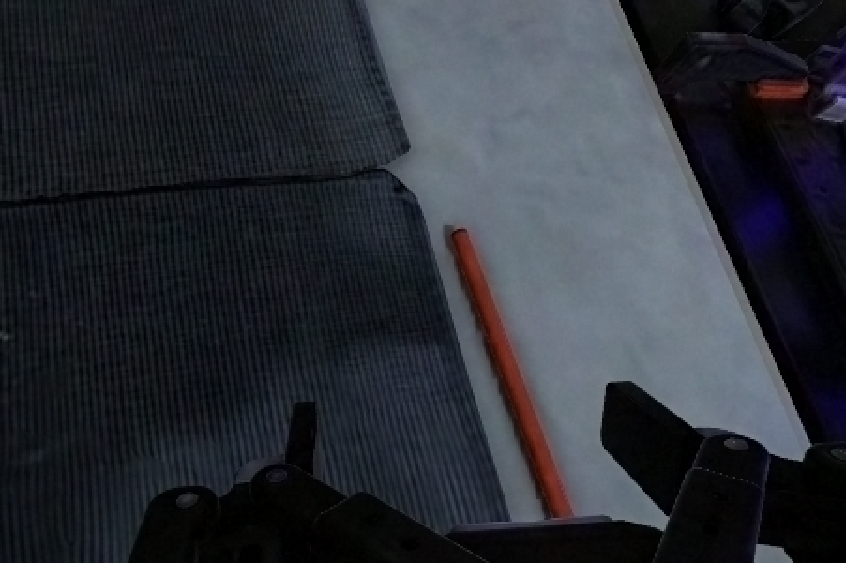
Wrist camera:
What is the full left/right, up/down, forward/back move of the jaws toward the red straw @ [488, 323]?
[a] right 0.029 m, up 0.006 m, forward 0.066 m
[b] left 0.029 m, up 0.006 m, forward 0.066 m

a

I want to know the distance between the gripper fingertips and pixel [366, 475].
[a] 0.056 m
[b] 0.006 m
[c] 0.027 m
[d] 0.013 m

a

How far to go forward till I'm level with pixel [633, 244]?
[a] 0.159 m
[b] 0.076 m
[c] 0.230 m
[d] 0.110 m

d

Hey, is the hand aimed at pixel [473, 160] to within about 0.05 m?
[a] Yes
[b] No

b

Pixel [633, 244] left of the gripper?
[a] Yes
[b] No

b

